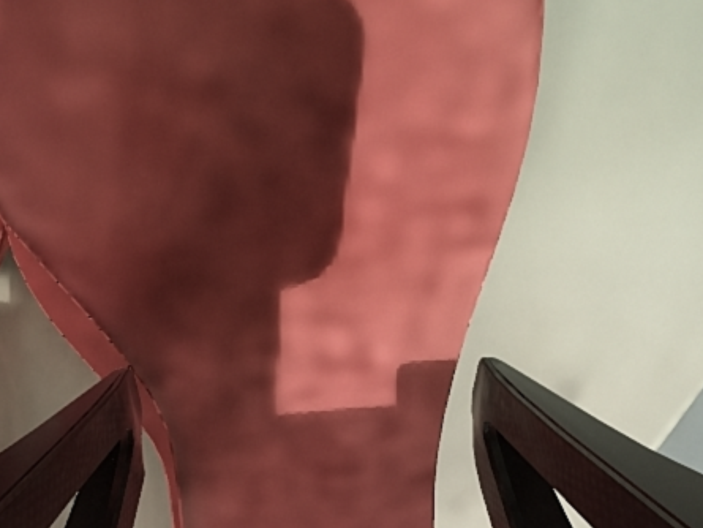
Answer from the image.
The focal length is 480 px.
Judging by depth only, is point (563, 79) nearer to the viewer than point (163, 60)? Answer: no
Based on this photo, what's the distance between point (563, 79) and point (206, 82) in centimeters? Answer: ~10.2 centimetres
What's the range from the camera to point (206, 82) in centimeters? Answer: Depth: 6.3 centimetres.
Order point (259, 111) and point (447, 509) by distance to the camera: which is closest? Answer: It looks like point (259, 111) is nearer.
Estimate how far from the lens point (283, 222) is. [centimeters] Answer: Approximately 7.4 centimetres.
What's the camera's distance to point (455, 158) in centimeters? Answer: 7.6 centimetres from the camera.
